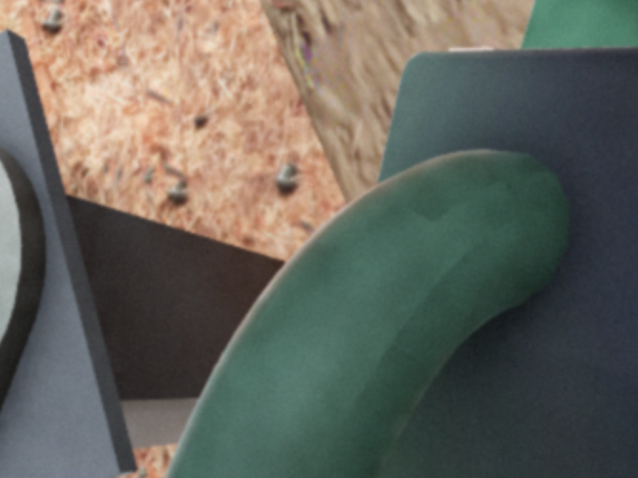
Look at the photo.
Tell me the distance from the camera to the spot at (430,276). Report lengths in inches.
4.2 inches.

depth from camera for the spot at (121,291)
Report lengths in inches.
17.8 inches.

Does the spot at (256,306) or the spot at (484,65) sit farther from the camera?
The spot at (484,65).

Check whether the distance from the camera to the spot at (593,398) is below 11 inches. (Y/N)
Y.

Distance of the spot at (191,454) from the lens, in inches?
4.0 inches.

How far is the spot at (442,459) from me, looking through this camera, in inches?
5.7 inches.

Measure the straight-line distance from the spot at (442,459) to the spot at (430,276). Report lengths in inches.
2.1 inches.

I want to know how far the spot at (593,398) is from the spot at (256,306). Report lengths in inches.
2.3 inches.

